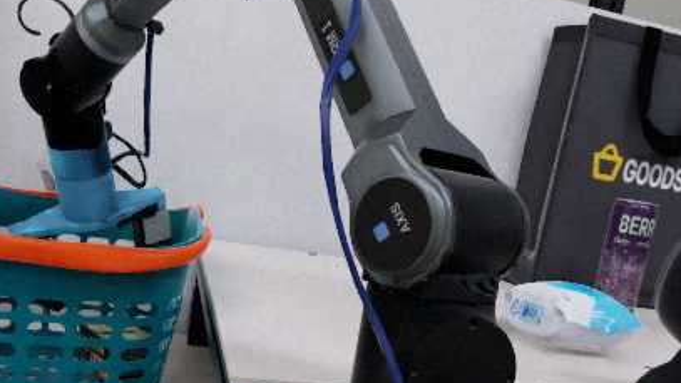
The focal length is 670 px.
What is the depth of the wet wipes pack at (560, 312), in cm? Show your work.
Real size ~ 13.7 cm
Endpoints: (503, 306), (640, 321)
Apparent size = sqrt((640 - 503)**2 + (321 - 306)**2) = 138 px
Distance from the camera = focal length * real size / apparent size = 670 * 13.7 / 138 = 66.5 cm
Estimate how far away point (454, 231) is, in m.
0.32
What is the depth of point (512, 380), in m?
0.34
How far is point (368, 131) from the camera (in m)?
0.38
